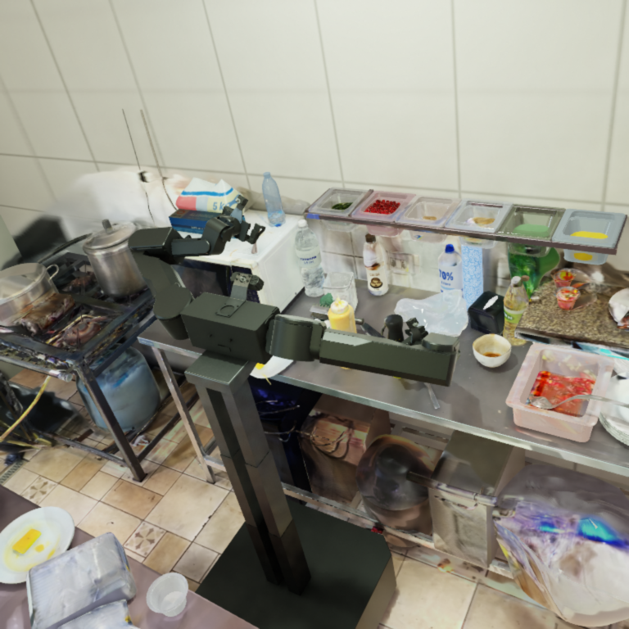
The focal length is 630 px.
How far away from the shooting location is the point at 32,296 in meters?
2.922

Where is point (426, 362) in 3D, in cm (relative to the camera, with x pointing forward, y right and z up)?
(155.7, 27.6, -11.8)

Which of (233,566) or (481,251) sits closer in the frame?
(481,251)

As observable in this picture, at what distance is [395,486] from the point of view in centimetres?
239.4

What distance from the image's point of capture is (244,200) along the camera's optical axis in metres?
1.965

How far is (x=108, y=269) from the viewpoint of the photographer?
9.551 feet

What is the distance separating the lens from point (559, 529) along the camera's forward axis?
1983 millimetres

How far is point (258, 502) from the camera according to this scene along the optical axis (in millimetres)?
2078

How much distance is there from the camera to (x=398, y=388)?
2045 millimetres

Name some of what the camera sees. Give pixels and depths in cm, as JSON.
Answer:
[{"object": "pressure cooker", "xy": [110, 243], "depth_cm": 287.8}, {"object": "white topping bottle", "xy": [373, 265], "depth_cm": 240.0}]

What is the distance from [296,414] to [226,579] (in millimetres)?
690

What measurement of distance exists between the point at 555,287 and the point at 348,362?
89.6 centimetres

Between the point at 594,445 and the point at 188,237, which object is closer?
the point at 594,445

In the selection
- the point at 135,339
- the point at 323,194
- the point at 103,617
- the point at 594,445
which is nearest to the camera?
the point at 103,617

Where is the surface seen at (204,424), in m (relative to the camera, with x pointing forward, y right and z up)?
(3.399, -0.594, -0.594)

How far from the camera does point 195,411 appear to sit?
3495 mm

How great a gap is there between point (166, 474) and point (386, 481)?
4.162 ft

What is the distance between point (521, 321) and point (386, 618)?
125.3cm
